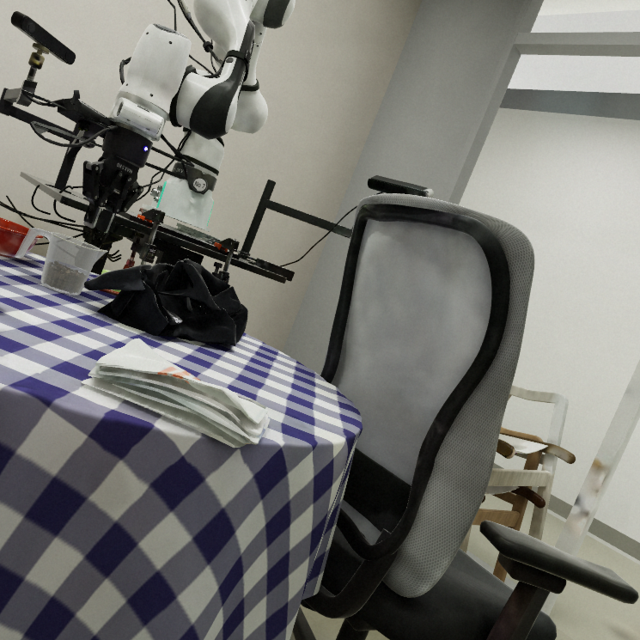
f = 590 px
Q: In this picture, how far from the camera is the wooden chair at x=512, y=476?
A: 217.6 centimeters.
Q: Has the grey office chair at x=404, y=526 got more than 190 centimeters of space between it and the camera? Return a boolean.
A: False
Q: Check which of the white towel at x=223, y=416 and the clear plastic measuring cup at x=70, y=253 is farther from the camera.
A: The clear plastic measuring cup.
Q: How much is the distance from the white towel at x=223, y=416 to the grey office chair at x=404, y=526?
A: 48.8 centimeters.
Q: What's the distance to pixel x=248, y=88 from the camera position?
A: 148.8 centimeters.
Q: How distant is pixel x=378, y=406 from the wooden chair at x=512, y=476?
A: 131.3 centimeters.
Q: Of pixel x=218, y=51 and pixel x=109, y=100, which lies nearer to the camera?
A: Pixel x=218, y=51.
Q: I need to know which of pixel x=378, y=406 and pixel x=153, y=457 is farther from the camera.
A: Pixel x=378, y=406.
